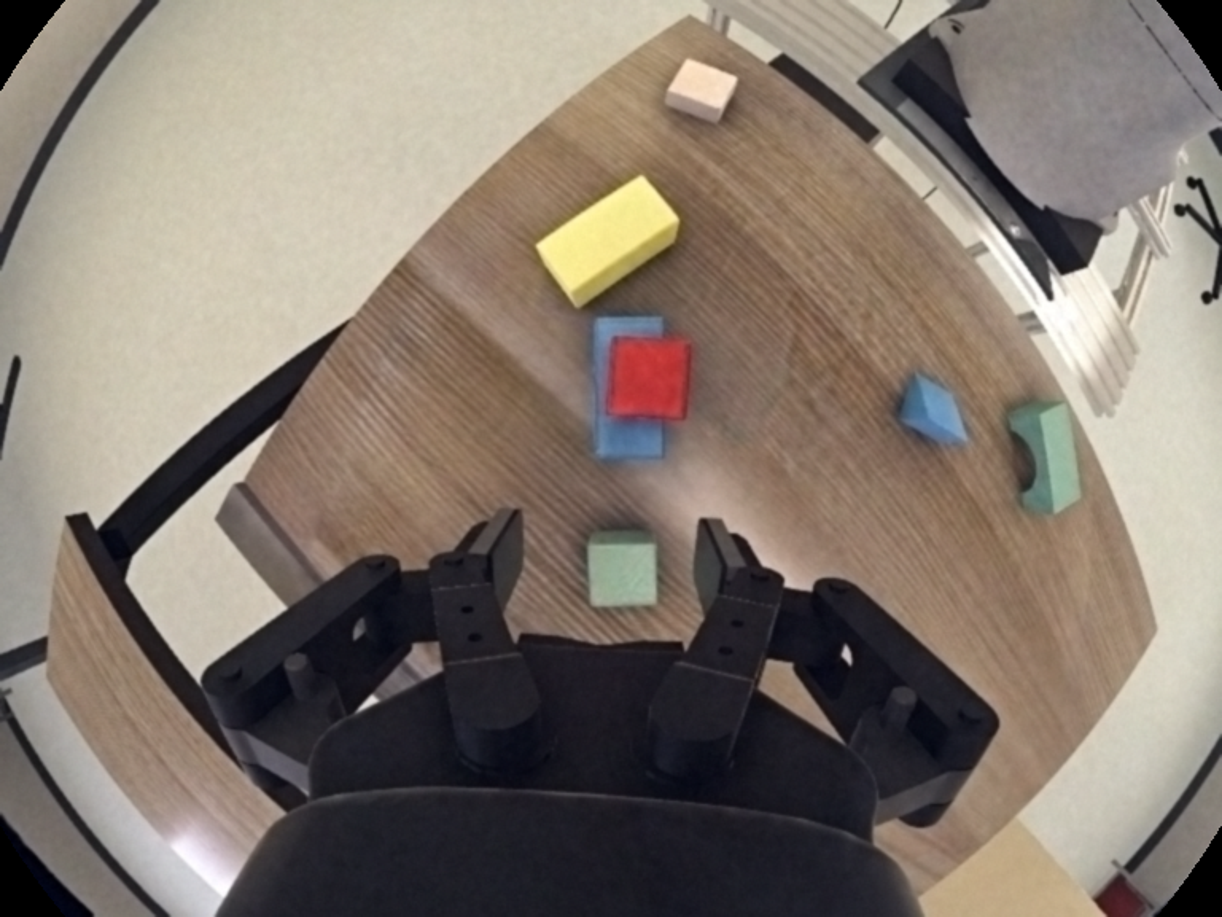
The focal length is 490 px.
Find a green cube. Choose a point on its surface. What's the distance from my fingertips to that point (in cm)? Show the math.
Where the fingertips would meet: at (609, 545), depth: about 15.4 cm
Green cube: at (618, 573), depth: about 21.1 cm
Forward = object depth - fingertip depth = 21.1 - 15.4 = 5.7 cm
Right of the fingertips: about 0.4 cm
Down from the fingertips: about 2.3 cm
Straight-line distance = sqrt(forward^2 + right^2 + down^2) = sqrt(5.7^2 + 0.4^2 + 2.3^2) = 6.2 cm
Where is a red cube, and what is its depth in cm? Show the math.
Position in the image: (659, 379)
Edges: (645, 418), (651, 337)
Span in pixels = sqrt((651 - 645)^2 + (418 - 337)^2) = 81 px
True span: about 2.9 cm
Distance from the camera = focal length * true span / span in pixels = 490 * 2.9 / 81 = 17.5 cm
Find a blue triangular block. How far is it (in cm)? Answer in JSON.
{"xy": [939, 403], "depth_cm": 21.3}
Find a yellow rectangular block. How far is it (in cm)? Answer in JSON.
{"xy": [610, 223], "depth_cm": 20.0}
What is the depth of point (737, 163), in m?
0.224
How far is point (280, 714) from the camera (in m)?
0.063
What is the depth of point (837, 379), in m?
0.230
